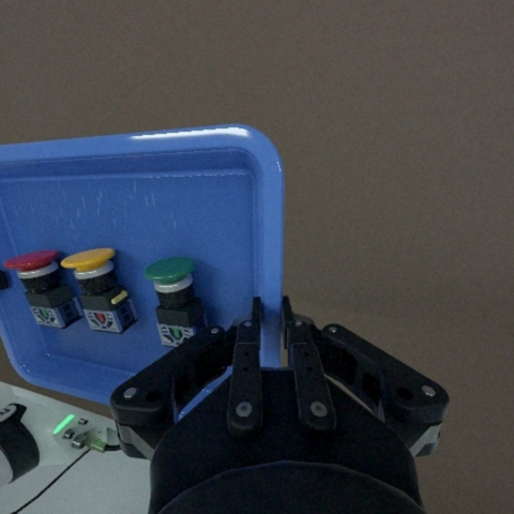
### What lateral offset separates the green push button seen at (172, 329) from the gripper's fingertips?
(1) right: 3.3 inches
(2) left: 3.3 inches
(2) left: 3.3 inches

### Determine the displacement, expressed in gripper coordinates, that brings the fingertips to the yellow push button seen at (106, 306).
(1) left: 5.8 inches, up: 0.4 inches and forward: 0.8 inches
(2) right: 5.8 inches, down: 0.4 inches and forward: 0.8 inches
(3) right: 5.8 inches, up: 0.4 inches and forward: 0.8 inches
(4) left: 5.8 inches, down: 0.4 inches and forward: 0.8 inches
(4) left: 5.8 inches, down: 0.4 inches and forward: 0.8 inches

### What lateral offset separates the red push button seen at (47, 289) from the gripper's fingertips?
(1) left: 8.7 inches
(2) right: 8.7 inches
(1) left: 8.7 inches

